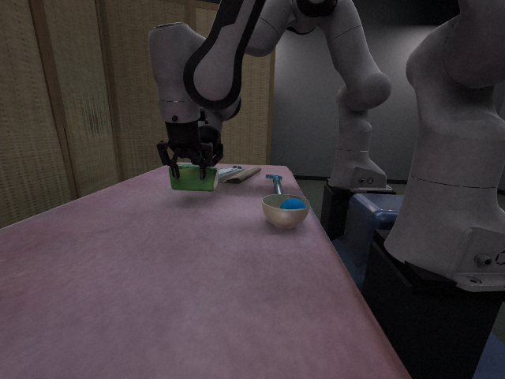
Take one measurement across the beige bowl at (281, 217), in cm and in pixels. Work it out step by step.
Real size ≈ 10.3 cm
Edges: (262, 211), (308, 211)
Size in pixels = 308 − 262 = 46 px
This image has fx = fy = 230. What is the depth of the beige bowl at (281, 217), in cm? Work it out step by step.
Distance = focal length × real size / size in pixels = 230 × 10.3 / 46 = 51.5 cm
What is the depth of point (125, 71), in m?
1.374
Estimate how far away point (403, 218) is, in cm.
39.3
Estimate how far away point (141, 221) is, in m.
0.547
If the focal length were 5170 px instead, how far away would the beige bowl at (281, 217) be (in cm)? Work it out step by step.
Distance = focal length × real size / size in pixels = 5170 × 10.3 / 46 = 1157.6 cm
